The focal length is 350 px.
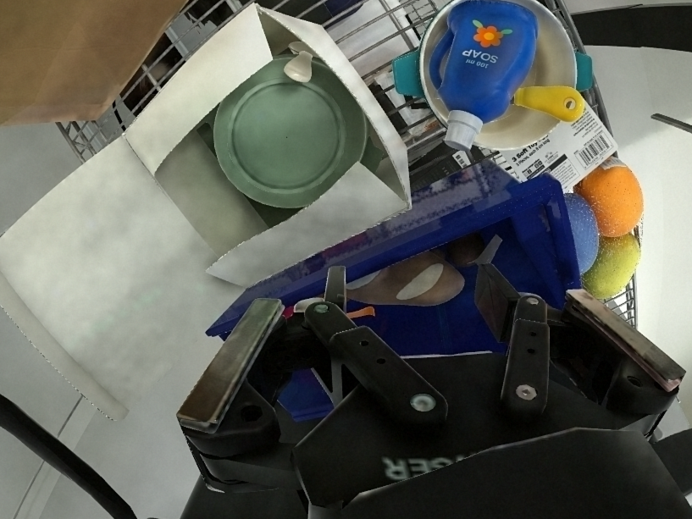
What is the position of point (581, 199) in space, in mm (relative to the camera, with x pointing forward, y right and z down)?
(276, 219, -55)

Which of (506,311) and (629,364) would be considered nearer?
(629,364)

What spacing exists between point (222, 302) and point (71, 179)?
0.432ft

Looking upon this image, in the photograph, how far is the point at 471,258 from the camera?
321 millimetres

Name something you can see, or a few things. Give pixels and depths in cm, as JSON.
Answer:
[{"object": "white cardboard box", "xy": [64, 278], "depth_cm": 16.9}, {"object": "blue toy bottle", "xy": [497, 64], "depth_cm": 19.8}]

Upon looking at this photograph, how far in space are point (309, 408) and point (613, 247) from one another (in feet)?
1.133

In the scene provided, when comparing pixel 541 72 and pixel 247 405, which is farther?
pixel 541 72

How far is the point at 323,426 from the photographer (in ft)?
0.251

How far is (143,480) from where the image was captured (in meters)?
0.689

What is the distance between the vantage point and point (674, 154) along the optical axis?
0.866 meters

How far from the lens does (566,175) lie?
0.277m

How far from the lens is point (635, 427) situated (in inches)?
2.76

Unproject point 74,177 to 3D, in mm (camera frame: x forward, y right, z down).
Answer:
(174, -172, -50)

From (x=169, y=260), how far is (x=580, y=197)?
346 millimetres

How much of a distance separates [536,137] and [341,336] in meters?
0.233

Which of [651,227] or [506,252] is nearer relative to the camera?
[506,252]

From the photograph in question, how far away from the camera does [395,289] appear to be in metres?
0.309

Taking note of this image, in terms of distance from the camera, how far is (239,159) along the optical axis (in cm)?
22.0
